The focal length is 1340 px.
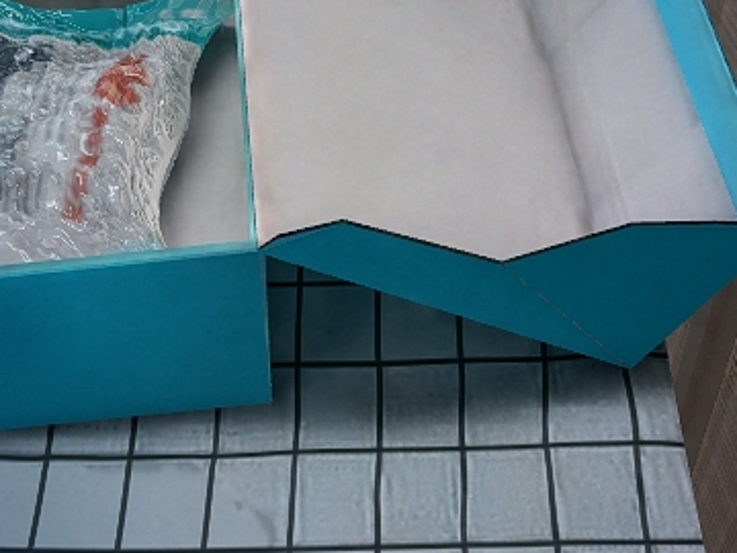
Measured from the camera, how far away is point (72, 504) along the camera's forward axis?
583mm

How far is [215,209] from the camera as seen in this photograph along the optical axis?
0.68 m

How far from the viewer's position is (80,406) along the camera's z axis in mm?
599

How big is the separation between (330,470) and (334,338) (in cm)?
7.1

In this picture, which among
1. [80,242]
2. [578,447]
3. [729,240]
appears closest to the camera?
[729,240]

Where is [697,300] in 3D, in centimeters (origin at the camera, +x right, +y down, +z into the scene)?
(14.0, 1.0, 57.5)

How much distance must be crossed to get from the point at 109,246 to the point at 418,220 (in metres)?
0.15

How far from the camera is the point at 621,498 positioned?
568mm

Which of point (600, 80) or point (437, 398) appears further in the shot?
point (600, 80)

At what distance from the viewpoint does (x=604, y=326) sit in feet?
1.89

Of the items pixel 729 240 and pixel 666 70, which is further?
pixel 666 70

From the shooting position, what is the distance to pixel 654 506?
0.56 meters

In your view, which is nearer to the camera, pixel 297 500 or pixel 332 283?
pixel 297 500

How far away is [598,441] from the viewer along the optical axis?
1.918 feet

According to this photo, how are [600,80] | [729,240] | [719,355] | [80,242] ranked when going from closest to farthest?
[729,240], [80,242], [600,80], [719,355]

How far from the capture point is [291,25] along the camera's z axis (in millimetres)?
641

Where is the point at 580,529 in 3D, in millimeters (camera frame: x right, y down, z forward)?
(88, 105, 560)

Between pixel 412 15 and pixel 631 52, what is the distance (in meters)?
0.11

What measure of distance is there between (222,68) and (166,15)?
42 millimetres

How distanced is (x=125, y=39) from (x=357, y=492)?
290 millimetres

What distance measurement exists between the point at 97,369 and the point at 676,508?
254 mm

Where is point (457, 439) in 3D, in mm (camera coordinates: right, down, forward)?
(39, 72, 592)

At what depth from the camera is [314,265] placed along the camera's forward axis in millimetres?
540
